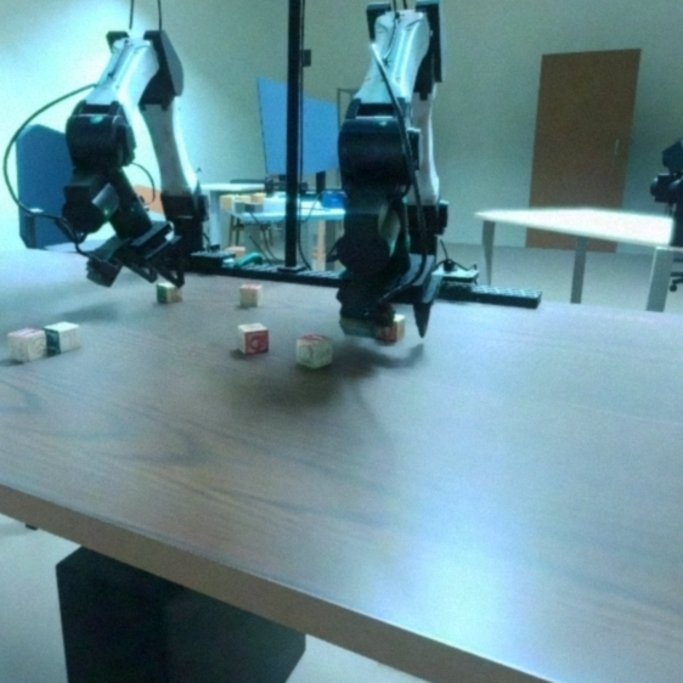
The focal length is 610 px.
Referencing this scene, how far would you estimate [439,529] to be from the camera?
398 millimetres

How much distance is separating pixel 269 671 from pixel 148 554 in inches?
33.60

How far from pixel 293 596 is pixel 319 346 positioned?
366 millimetres

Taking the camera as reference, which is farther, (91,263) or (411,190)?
(411,190)

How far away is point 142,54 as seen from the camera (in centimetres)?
90.0

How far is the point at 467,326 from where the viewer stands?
34.35 inches

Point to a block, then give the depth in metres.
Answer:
(57,343), 0.711 metres

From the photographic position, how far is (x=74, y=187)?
2.523ft

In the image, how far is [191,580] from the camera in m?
0.37

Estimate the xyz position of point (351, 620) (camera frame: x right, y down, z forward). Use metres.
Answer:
(0.005, 0.145, 0.328)

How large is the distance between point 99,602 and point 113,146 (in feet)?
2.02

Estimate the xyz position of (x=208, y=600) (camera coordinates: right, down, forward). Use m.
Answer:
(-0.191, 0.368, 0.880)

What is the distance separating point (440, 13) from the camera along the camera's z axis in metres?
0.73

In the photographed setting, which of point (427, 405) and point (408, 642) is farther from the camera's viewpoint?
point (427, 405)

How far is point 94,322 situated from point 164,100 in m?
0.42

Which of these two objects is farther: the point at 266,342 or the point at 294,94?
the point at 294,94

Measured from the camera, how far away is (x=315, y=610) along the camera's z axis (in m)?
0.34

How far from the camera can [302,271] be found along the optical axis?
1.16 meters
